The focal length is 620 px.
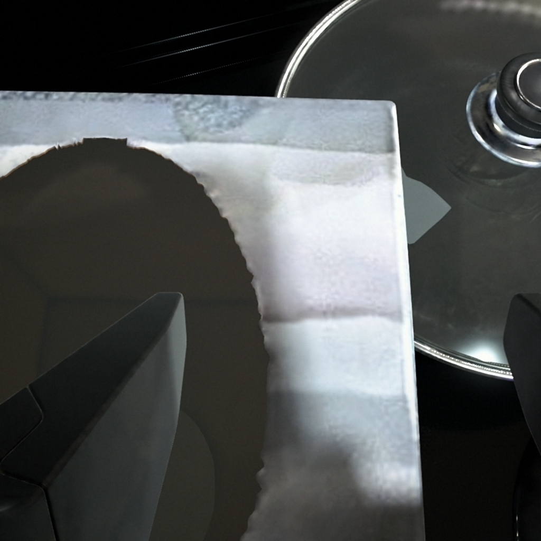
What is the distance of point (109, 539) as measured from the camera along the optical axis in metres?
0.068

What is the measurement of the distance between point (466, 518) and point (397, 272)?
0.916 ft

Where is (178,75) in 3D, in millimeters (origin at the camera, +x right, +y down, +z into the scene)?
(-66, -140, 445)

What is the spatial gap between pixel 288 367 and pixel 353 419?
1.3cm

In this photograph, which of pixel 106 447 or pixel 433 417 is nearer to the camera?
pixel 106 447

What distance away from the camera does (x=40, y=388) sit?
6.8 centimetres

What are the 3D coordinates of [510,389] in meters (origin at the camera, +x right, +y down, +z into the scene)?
(0.141, 0.070, 0.365)

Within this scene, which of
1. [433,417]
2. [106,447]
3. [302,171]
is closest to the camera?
[106,447]

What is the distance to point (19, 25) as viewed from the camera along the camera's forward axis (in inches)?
16.30

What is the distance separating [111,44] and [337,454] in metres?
0.411

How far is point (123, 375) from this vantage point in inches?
2.82

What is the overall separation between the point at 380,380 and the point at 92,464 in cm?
5.3

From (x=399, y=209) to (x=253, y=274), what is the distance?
3.0cm

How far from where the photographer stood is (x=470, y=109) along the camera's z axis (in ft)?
1.049

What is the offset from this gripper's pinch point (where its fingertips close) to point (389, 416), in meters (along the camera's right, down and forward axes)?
(0.007, 0.015, -0.004)

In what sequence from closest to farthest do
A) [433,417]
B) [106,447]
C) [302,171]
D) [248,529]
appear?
[106,447] → [248,529] → [302,171] → [433,417]

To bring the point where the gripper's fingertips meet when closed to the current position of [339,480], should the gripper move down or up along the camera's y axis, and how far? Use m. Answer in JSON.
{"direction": "down", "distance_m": 0.024}

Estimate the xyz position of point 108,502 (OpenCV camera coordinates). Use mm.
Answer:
(-18, 25, 67)

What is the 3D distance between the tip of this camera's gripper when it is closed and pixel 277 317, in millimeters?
11

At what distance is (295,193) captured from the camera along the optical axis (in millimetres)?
114

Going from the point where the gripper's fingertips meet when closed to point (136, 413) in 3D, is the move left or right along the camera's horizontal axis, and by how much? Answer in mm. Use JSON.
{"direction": "left", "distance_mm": 29}

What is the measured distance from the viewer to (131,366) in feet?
0.242

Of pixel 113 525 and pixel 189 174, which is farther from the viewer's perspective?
pixel 189 174

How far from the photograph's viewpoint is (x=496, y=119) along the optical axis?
31.2 centimetres

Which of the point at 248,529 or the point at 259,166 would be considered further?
the point at 259,166

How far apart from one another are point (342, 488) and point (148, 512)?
30 millimetres

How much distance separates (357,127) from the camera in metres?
0.120
